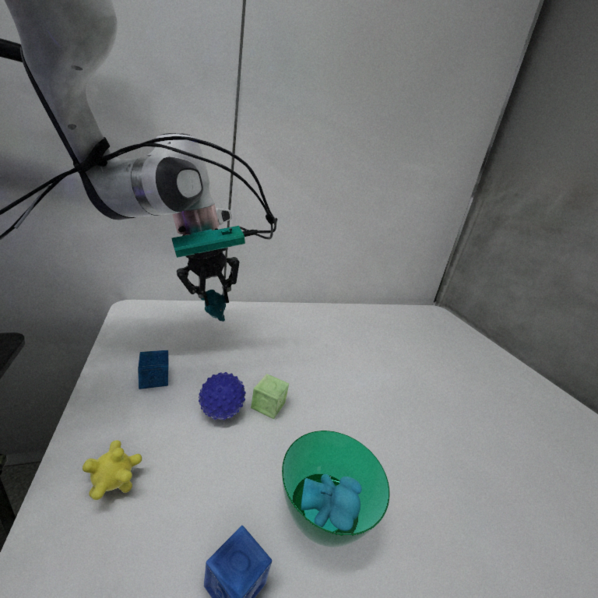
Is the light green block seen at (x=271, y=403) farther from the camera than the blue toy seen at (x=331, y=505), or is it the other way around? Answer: the light green block
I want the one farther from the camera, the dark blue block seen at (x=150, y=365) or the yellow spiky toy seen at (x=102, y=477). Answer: the dark blue block
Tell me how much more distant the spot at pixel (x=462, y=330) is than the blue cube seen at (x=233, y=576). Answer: 796 mm
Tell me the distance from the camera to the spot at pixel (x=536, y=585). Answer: 426 mm
